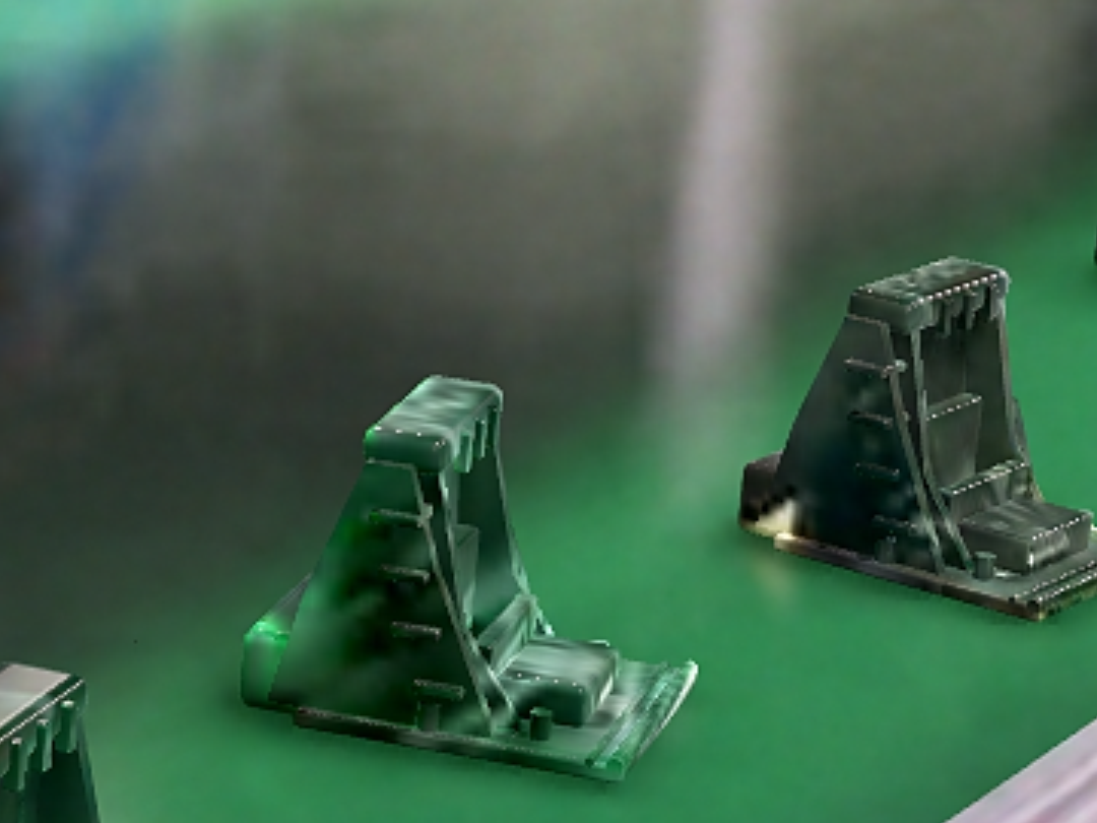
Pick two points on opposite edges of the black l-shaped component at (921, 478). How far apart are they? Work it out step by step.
True size ≈ 6.4 cm
Edges: (835, 339), (1006, 615)
Size in pixels = √((1006 − 835)² + (615 − 339)²) = 325 px
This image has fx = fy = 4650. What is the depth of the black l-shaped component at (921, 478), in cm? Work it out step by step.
Depth = focal length × true size / size in pixels = 4650 × 6.4 / 325 = 91.6 cm
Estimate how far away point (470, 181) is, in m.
1.22
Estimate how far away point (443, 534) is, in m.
0.81
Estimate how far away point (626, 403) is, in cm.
103.0
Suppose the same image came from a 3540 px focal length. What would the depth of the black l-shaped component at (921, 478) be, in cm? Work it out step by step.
Depth = focal length × true size / size in pixels = 3540 × 6.4 / 325 = 69.7 cm
